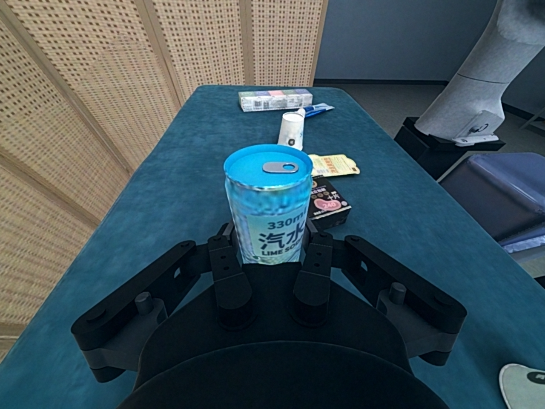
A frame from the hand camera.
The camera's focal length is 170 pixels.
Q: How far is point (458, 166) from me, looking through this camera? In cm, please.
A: Around 46.4 cm.
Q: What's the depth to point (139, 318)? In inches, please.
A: Estimated at 2.6 in.
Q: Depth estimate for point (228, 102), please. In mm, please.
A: 666 mm.
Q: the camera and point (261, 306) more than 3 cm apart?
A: Yes
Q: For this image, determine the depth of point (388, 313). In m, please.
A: I'd say 0.065 m.
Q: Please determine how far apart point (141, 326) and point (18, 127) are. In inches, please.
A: Close to 43.2 in.
